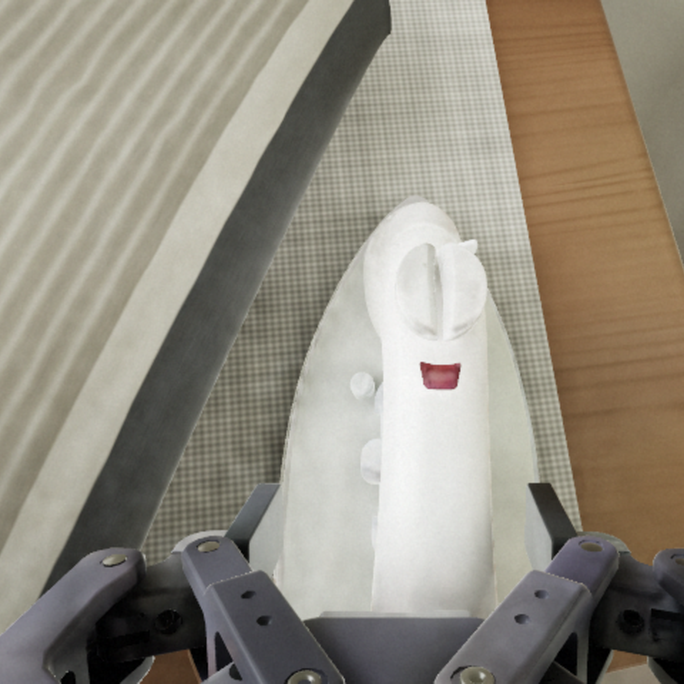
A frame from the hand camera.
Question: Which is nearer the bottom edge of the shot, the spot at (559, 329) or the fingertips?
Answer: The fingertips are nearer the bottom of the shot than the spot at (559, 329).

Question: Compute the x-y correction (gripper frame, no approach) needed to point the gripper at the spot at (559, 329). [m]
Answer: The alignment correction needed for the spot at (559, 329) in gripper coordinates is 0.080 m to the right and 0.034 m up.

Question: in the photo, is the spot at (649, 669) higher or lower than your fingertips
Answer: In the photo, the spot at (649, 669) appears lower than the fingertips.

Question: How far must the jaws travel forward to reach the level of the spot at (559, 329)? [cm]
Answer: That'd be 13.7 cm.

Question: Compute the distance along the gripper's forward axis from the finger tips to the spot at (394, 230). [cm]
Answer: Approximately 6.9 cm.

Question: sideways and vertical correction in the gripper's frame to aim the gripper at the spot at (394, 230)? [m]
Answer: Shift 0.005 m to the left and 0.085 m up.

